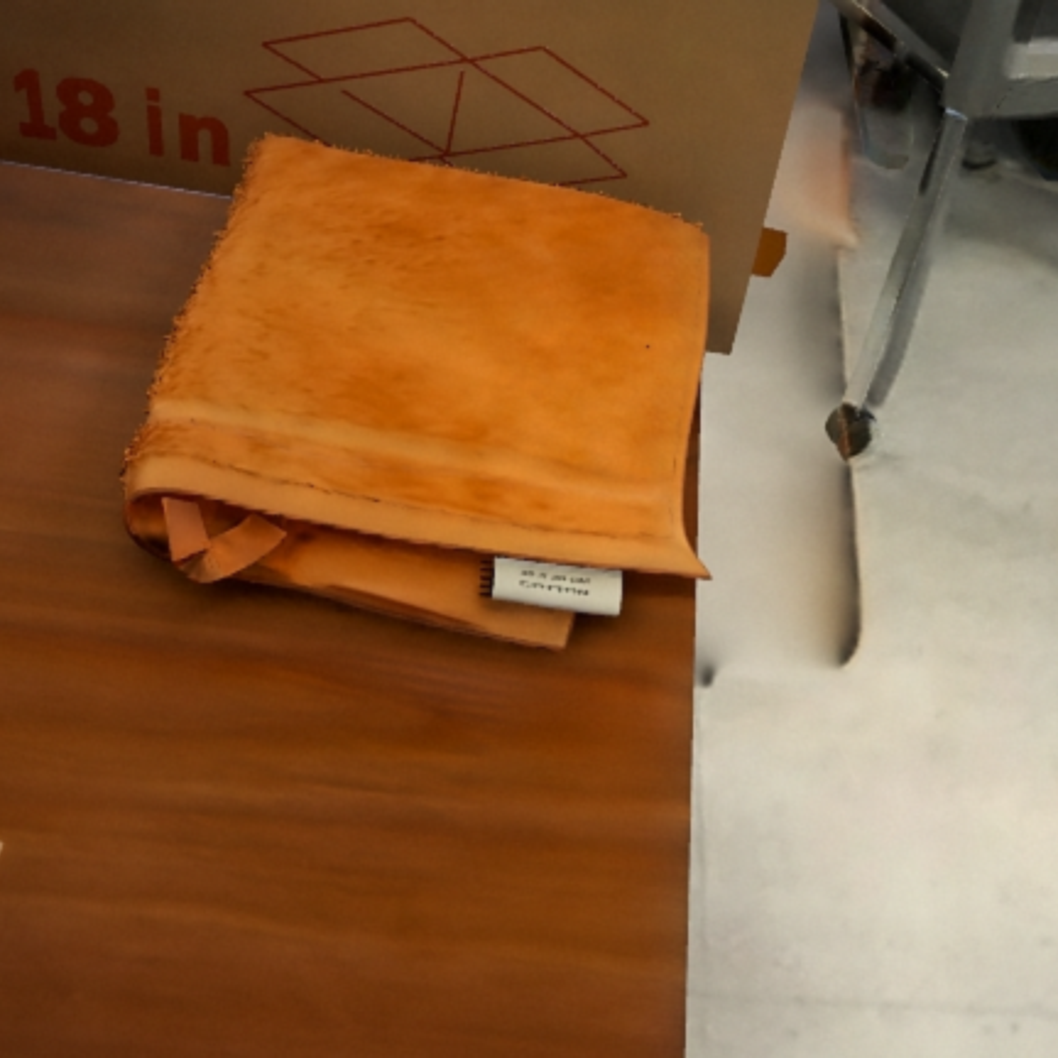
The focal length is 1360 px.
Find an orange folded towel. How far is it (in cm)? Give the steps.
Pixel: (324, 383)
Endpoints: (166, 342), (687, 443)
Apparent size = √((687 − 166)² + (443 − 342)²) = 531 px
True size ≈ 16.9 cm
Distance from the camera = focal length × true size / apparent size = 1360 × 16.9 / 531 = 43.3 cm
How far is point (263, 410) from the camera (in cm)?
41.7
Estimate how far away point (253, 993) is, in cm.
34.9
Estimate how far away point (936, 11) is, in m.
1.19
